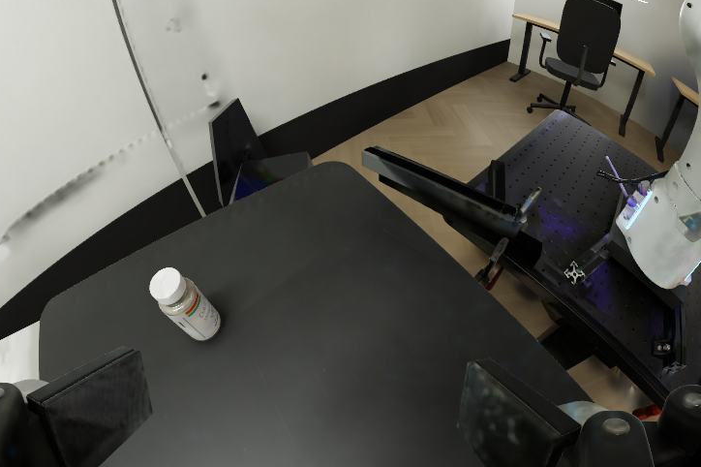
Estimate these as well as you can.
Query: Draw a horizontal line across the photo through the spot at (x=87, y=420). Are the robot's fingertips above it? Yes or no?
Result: Yes.
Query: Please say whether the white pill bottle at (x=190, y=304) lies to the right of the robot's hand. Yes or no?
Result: No.
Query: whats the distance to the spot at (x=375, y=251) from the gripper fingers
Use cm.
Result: Roughly 35.1 centimeters.
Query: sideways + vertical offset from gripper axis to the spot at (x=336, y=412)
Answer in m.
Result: Aligning the claw with the spot at (x=336, y=412) in the gripper frame takes 0.016 meters right and 0.154 meters down.
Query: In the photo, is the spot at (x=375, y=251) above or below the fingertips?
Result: In the photo, the spot at (x=375, y=251) is above the fingertips.
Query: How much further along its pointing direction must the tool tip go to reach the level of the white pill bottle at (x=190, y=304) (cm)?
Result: Roughly 21.8 centimeters ahead of the tips.
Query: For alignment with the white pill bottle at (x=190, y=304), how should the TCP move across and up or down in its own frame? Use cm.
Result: It's 14.2 centimeters left and 3.9 centimeters down in the gripper's frame.
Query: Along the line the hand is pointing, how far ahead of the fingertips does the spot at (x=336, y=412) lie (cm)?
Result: Around 20.7 centimeters to go.
